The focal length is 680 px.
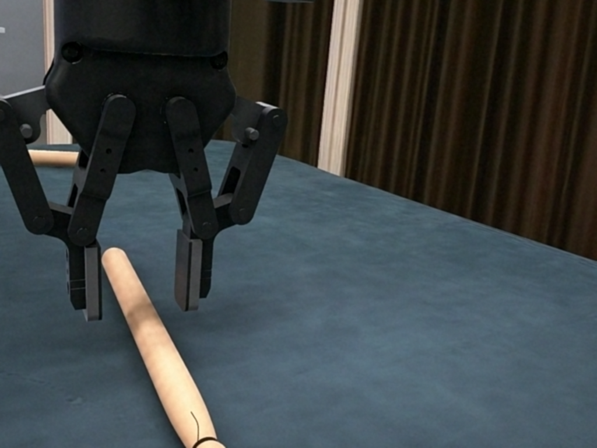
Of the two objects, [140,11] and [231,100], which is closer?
[140,11]

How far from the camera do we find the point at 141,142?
0.302 metres

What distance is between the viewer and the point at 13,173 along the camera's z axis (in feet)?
0.927

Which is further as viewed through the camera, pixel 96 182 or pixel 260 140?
pixel 260 140

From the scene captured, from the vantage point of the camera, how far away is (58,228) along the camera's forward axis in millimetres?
301

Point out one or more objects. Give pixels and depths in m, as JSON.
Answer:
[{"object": "wooden drumstick", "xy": [172, 382], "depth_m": 0.283}]

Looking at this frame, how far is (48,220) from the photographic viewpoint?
29.3cm

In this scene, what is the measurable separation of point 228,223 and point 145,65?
0.086 m

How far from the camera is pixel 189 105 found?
297 millimetres

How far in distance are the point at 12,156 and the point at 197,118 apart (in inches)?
3.09

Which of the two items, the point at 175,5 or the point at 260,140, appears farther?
the point at 260,140

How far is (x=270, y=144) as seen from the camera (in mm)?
327

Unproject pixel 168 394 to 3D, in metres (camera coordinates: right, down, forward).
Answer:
(-0.053, 0.070, 0.278)

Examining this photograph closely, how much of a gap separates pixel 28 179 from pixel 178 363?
0.332 ft

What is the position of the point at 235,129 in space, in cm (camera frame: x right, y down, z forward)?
(-3.0, -4.5, 32.8)

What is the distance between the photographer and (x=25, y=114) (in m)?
0.285

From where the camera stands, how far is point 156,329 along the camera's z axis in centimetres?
32.8

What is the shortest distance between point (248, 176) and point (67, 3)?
0.109m
